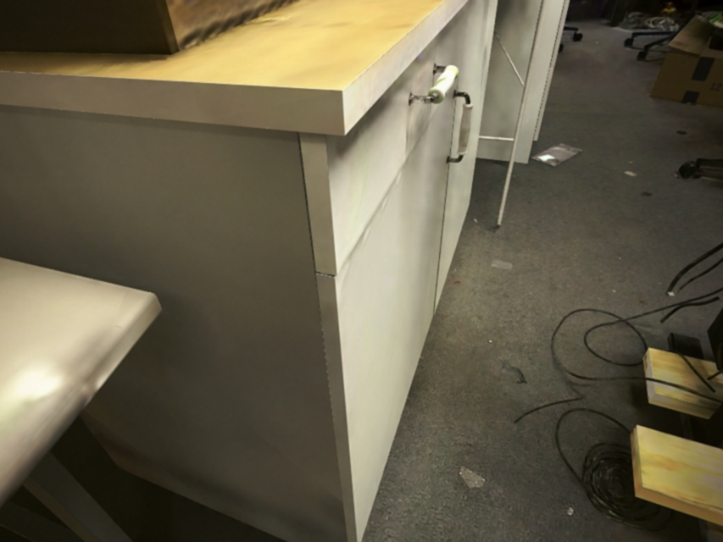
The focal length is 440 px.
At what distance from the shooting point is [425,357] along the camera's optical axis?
4.046 ft

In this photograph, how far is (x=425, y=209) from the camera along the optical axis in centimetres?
75.3

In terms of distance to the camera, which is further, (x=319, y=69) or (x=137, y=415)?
(x=137, y=415)

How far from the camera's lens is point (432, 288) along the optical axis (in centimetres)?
107.2

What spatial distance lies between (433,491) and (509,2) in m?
1.776

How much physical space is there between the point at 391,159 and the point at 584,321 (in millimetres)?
1093

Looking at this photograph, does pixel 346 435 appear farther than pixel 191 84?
Yes

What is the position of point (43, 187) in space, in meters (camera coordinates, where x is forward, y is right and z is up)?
(0.431, -0.325, 0.085)

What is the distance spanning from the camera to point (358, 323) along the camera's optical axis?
475 mm

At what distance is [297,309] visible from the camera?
16.29 inches

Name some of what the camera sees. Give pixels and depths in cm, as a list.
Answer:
- clear bag (556, 157): 214.2 cm
- chair (692, 169): 191.3 cm

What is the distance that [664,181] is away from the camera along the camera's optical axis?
1.940 meters

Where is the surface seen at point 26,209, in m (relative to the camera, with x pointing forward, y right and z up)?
(0.466, -0.372, 0.068)

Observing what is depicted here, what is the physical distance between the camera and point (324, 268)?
36.7cm

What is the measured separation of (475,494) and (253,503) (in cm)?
46.6

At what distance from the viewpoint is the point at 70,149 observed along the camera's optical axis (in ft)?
1.254

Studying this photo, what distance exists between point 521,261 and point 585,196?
56.0 centimetres
